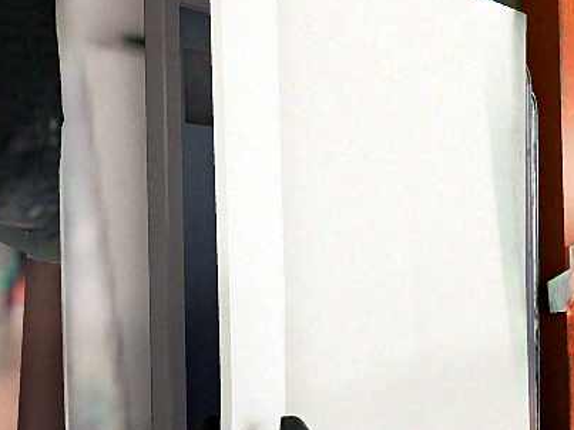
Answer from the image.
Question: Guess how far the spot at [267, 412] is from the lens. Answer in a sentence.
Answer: From where the picture was taken, the spot at [267, 412] is about 0.125 m away.

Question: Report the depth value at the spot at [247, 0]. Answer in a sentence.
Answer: The z-distance from the camera to the spot at [247, 0] is 0.115 m.

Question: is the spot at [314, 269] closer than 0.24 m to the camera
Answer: yes

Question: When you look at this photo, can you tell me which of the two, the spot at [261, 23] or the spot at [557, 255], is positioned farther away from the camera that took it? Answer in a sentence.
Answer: Comparing how far the spot at [261, 23] and the spot at [557, 255] are from the camera, the farther is the spot at [557, 255].

